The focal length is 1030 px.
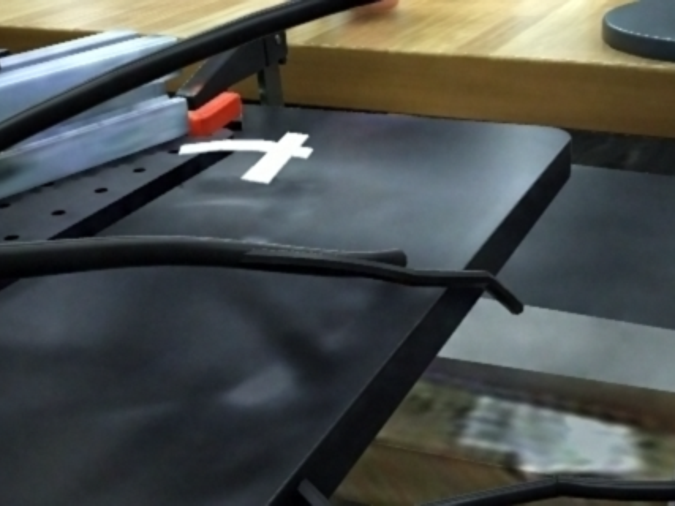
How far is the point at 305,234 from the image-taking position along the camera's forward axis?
37.9 cm

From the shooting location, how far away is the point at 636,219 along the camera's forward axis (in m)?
1.851

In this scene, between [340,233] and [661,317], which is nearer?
[340,233]

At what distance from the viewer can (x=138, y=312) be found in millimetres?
328

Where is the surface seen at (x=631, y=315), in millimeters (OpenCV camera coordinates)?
(434, 92, 1519)

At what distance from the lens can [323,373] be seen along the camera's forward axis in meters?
0.286

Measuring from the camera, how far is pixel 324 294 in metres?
0.332

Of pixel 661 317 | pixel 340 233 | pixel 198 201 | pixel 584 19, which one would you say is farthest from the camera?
pixel 661 317

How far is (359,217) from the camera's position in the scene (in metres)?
0.392

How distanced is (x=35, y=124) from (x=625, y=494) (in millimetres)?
152

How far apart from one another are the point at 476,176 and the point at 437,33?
0.286 meters

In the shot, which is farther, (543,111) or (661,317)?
(661,317)

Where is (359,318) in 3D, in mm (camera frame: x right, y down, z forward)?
(7, 20, 315)

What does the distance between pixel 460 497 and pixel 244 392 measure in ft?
0.220

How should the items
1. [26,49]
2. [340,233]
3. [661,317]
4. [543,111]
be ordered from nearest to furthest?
[340,233] → [543,111] → [26,49] → [661,317]

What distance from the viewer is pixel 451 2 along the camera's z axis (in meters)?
0.783

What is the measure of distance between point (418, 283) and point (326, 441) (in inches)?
2.79

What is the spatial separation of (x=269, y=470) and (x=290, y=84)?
1.599 ft

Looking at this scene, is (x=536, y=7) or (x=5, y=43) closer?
(x=536, y=7)

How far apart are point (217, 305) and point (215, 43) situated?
17.1cm

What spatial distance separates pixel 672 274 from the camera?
64.40 inches

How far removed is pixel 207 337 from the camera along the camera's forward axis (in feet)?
1.016

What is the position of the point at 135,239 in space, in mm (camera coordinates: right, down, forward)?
(-51, -3, 259)
